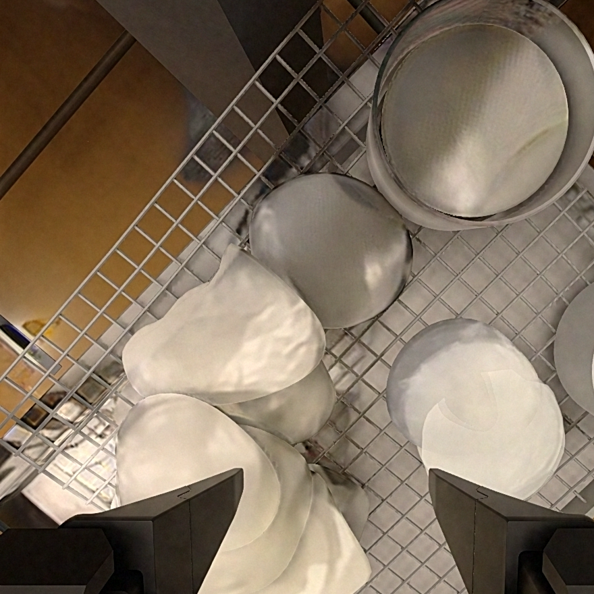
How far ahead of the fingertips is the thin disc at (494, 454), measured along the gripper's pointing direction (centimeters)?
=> roughly 15.7 centimeters
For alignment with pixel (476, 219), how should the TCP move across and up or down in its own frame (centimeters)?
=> 11.0 centimeters to the right, 12.8 centimeters up
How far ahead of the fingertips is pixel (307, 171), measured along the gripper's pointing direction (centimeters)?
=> roughly 15.8 centimeters
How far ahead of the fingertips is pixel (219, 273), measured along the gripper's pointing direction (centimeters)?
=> roughly 11.3 centimeters
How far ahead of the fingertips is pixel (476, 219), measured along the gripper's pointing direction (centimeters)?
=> roughly 14.8 centimeters
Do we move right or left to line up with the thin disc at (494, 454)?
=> right
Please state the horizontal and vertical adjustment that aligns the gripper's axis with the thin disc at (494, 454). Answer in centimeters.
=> 13.5 centimeters to the right, 7.6 centimeters down
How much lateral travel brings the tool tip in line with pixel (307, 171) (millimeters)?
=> 27 millimeters to the left
